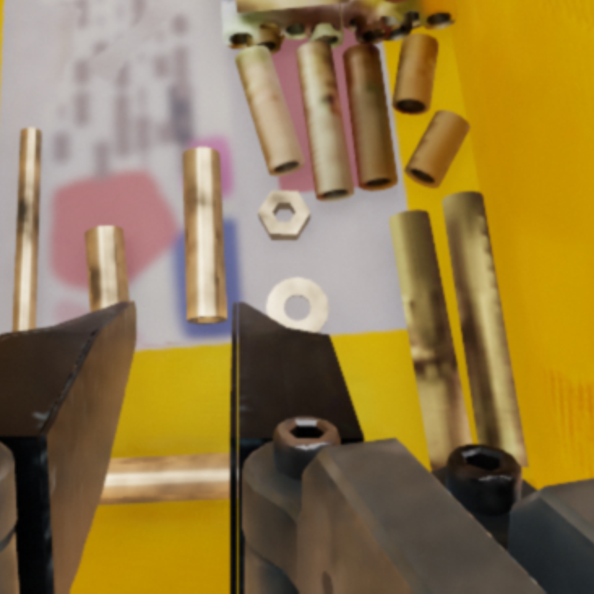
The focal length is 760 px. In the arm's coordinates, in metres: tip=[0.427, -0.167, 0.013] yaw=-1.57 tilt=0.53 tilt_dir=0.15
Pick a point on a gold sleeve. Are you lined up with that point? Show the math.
Gold sleeve: pixel (205, 292)
Going straight down, the gripper lands at: (208, 347)
Error right in the picture ≈ 0.000 m
Error up in the picture ≈ 0.010 m
Picture right, in the arm's axes = (cos(yaw), sin(yaw)) = (cos(-1.57), sin(-1.57)) = (0.001, -1.000)
Picture up, in the arm's axes = (-sin(yaw), cos(yaw)) = (1.000, 0.001)
Move = error right · picture right + error up · picture up = 0.000 · (0.001, -1.000) + 0.010 · (1.000, 0.001) = (0.010, 0.000) m
Goal = tip + move = (0.427, -0.167) + (0.010, 0.000) = (0.437, -0.167) m
Distance to move = √(0.010² + 0.000²) = 0.010 m
Lined up (within 0.02 m)? 0.010 < 0.02, so yes
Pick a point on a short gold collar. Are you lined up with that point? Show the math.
Short gold collar: pixel (101, 244)
Going straight down, the gripper lands at: (208, 347)
Error right in the picture ≈ -0.022 m
Error up in the picture ≈ 0.021 m
Picture right, in the arm's axes = (cos(yaw), sin(yaw)) = (cos(-1.57), sin(-1.57)) = (0.001, -1.000)
Picture up, in the arm's axes = (-sin(yaw), cos(yaw)) = (1.000, 0.001)
Move = error right · picture right + error up · picture up = -0.022 · (0.001, -1.000) + 0.021 · (1.000, 0.001) = (0.021, 0.022) m
Goal = tip + move = (0.427, -0.167) + (0.021, 0.022) = (0.448, -0.145) m
Distance to move = √(0.021² + 0.022²) = 0.030 m
Lined up (within 0.02 m)? 0.030 ≥ 0.02, so no
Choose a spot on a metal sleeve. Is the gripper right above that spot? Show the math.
Metal sleeve: pixel (314, 94)
Going straight down, the gripper lands at: (208, 347)
Error right in the picture ≈ 0.023 m
Error up in the picture ≈ 0.054 m
Picture right, in the arm's axes = (cos(yaw), sin(yaw)) = (cos(-1.57), sin(-1.57)) = (0.001, -1.000)
Picture up, in the arm's axes = (-sin(yaw), cos(yaw)) = (1.000, 0.001)
Move = error right · picture right + error up · picture up = 0.023 · (0.001, -1.000) + 0.054 · (1.000, 0.001) = (0.054, -0.023) m
Goal = tip + move = (0.427, -0.167) + (0.054, -0.023) = (0.481, -0.190) m
Distance to move = √(0.054² + (-0.023)²) = 0.059 m
Lined up (within 0.02 m)? 0.059 ≥ 0.02, so no
